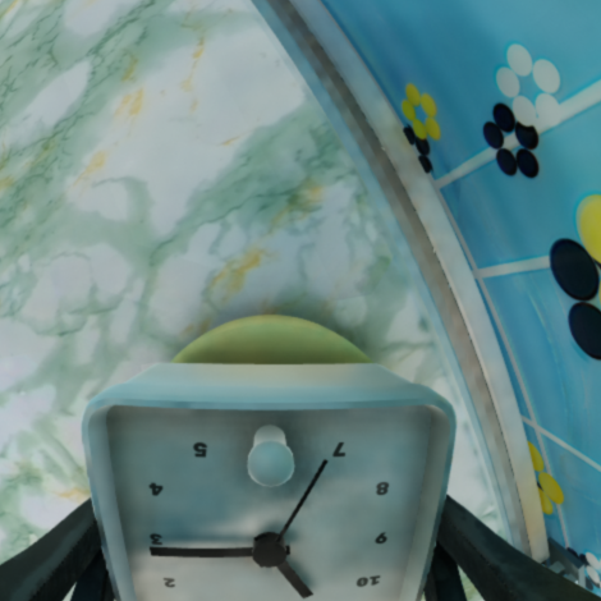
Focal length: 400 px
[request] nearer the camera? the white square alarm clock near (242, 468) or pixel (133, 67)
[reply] the white square alarm clock near (242, 468)
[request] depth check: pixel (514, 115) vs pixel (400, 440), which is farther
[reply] pixel (514, 115)
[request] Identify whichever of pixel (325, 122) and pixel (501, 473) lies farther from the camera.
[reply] pixel (501, 473)
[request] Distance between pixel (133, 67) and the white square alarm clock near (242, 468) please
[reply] around 17.5 cm
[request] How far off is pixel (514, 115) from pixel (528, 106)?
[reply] around 1.0 cm
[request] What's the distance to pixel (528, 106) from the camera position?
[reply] around 12.1 cm
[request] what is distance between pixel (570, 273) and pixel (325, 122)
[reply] around 12.4 cm
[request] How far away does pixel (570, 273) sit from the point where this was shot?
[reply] around 14.3 cm
